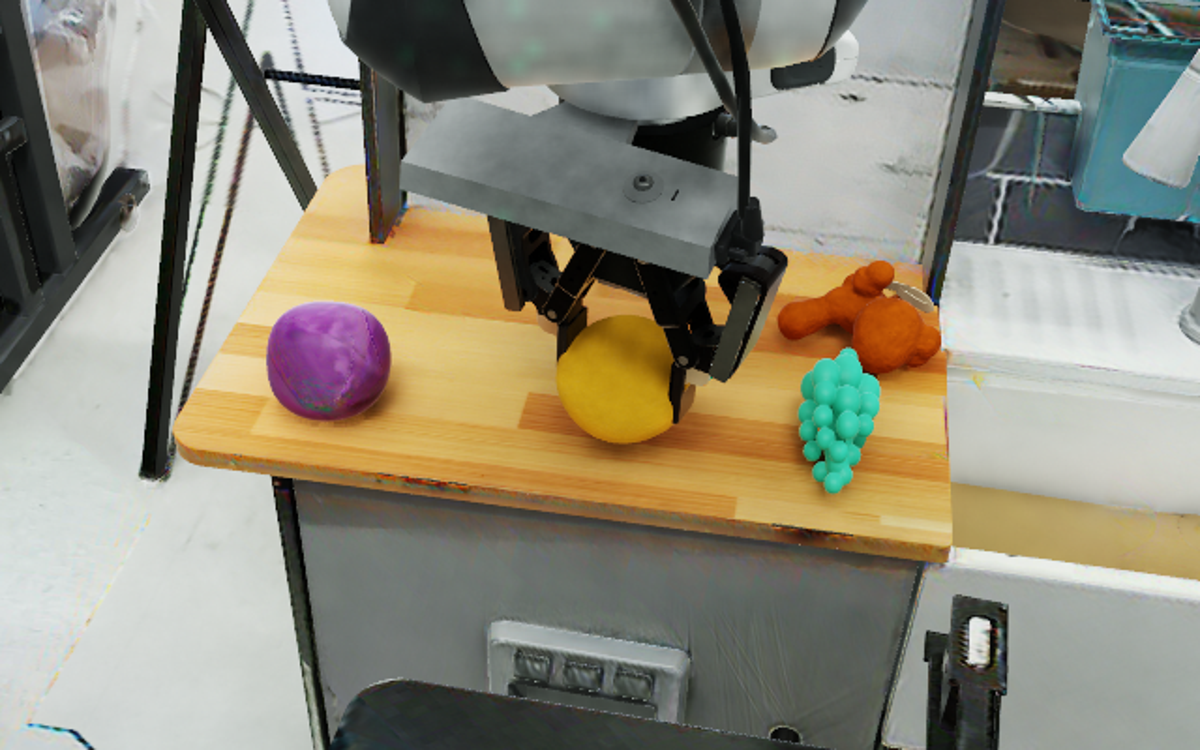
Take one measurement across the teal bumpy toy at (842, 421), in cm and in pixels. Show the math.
Physical span ≈ 3.8 cm
Edge pixels: (798, 416), (873, 425)
Span in pixels = √((873 − 798)² + (425 − 416)²) = 76 px
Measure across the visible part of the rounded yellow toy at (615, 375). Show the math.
Physical span ≈ 6.4 cm
Edge pixels: (615, 315), (615, 442)
Span in pixels = 442 − 315 = 127 px
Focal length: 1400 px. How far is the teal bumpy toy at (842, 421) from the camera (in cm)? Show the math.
Depth = focal length × physical span / span in pixels = 1400 × 3.8 / 76 = 70.0 cm
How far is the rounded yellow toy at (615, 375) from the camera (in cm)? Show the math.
Depth = focal length × physical span / span in pixels = 1400 × 6.4 / 127 = 70.6 cm
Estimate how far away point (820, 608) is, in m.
0.716
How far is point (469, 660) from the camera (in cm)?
79.4
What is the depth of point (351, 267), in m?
0.839
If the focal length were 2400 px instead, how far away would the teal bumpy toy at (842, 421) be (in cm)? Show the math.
Depth = focal length × physical span / span in pixels = 2400 × 3.8 / 76 = 120.0 cm
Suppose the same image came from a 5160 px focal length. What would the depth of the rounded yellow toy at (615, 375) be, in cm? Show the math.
Depth = focal length × physical span / span in pixels = 5160 × 6.4 / 127 = 260.0 cm
